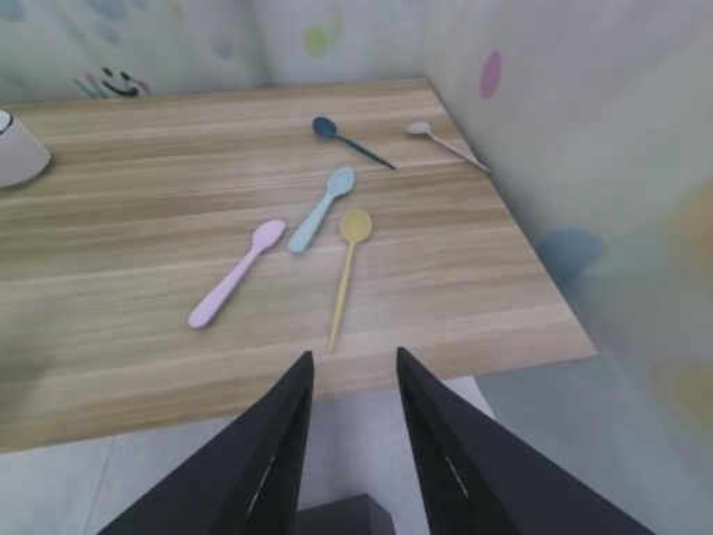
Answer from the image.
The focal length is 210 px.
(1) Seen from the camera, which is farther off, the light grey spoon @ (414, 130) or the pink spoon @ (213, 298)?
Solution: Ranking the light grey spoon @ (414, 130) and the pink spoon @ (213, 298) by depth, the farther comes out as the light grey spoon.
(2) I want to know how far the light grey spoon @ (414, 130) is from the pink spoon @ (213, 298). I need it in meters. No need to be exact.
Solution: The real-world distance between the light grey spoon @ (414, 130) and the pink spoon @ (213, 298) is approximately 0.40 m.
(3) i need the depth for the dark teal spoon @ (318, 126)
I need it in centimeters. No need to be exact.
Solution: Along the camera's viewing axis, the dark teal spoon @ (318, 126) is 38 cm out.
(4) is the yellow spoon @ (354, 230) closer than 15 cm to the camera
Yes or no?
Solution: No
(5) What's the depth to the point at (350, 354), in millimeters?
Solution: The point at (350, 354) is at a depth of 212 mm.
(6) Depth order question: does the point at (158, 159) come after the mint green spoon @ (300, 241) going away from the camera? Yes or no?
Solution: Yes
